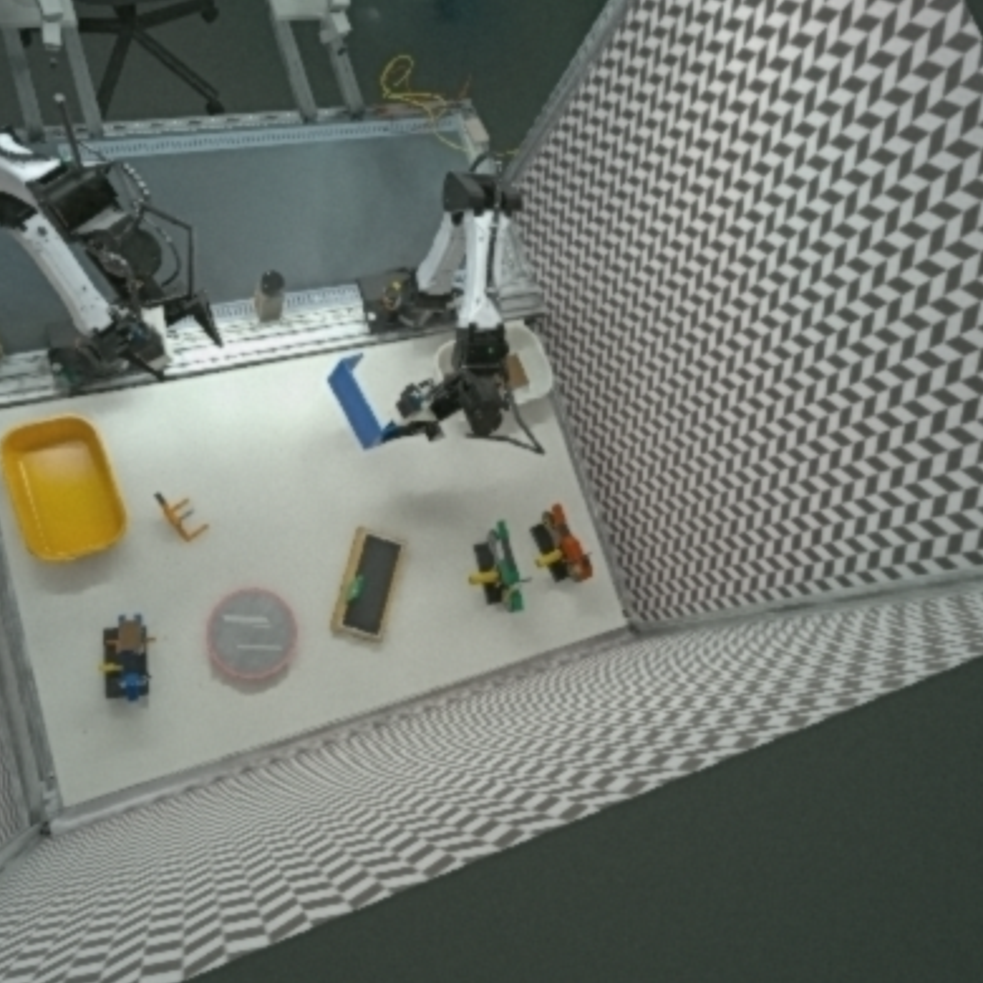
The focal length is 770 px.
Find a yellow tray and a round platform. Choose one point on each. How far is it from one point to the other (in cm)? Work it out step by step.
Yellow tray: pixel (64, 475), depth ~ 135.9 cm
Round platform: pixel (238, 626), depth ~ 135.9 cm
Offset across the image ~ 40.8 cm
Depth offset = 135.9 - 135.9 = 0.0 cm
Straight-line distance = sqrt(offset across the image**2 + depth offset**2) = sqrt(40.8**2 + 0.0**2) = 40.8 cm
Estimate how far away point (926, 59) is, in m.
0.871
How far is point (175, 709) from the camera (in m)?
1.324
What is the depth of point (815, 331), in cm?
108.7
